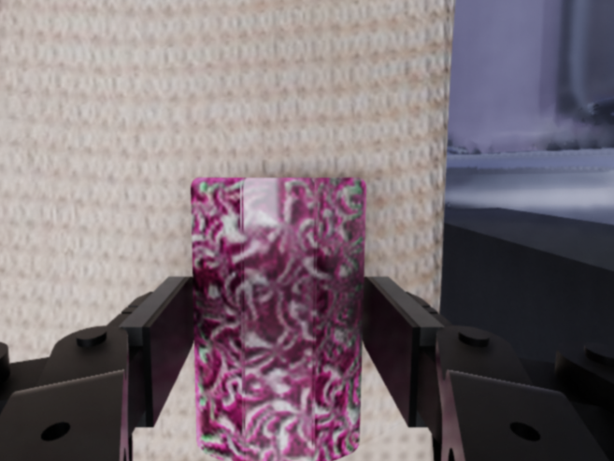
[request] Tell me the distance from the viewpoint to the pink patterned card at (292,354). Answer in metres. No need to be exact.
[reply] 0.10 metres
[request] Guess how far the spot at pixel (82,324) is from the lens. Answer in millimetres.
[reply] 144 millimetres
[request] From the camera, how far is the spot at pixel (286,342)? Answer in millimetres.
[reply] 101 millimetres
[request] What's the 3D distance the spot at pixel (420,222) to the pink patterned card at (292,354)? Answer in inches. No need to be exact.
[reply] 3 inches
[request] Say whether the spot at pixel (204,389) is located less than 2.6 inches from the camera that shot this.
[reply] no
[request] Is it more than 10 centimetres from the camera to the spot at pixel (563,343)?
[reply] no
